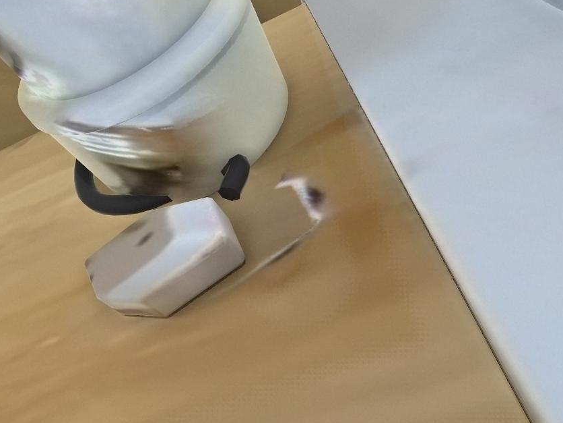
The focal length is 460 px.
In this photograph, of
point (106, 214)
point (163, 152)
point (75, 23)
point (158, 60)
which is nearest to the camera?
point (75, 23)

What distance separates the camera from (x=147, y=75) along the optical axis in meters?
0.201

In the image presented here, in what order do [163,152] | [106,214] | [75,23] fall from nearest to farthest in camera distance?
[75,23]
[163,152]
[106,214]

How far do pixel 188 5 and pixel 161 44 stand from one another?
0.070 ft

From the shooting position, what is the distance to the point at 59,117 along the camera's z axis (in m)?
0.211

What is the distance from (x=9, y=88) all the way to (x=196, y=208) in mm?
226

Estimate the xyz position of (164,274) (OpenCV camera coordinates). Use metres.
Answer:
(-0.052, 0.028, 0.201)

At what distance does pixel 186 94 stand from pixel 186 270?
0.262 feet

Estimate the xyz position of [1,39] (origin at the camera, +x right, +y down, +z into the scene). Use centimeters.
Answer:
(-11.8, -7.2, 19.1)

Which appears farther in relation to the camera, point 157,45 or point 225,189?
point 225,189

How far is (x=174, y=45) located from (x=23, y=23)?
0.195 feet

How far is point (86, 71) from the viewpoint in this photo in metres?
0.198

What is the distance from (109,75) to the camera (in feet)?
0.660

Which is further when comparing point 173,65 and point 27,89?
point 27,89

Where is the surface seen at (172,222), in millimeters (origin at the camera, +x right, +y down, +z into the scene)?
(-52, 5, 218)

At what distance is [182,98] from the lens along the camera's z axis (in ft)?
0.688

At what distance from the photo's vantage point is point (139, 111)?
204 millimetres

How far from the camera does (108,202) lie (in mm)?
262

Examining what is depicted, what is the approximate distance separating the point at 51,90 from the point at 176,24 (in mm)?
66

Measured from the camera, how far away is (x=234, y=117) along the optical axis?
23.3 centimetres

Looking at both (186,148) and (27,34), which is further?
(186,148)

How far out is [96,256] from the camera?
22.4 cm
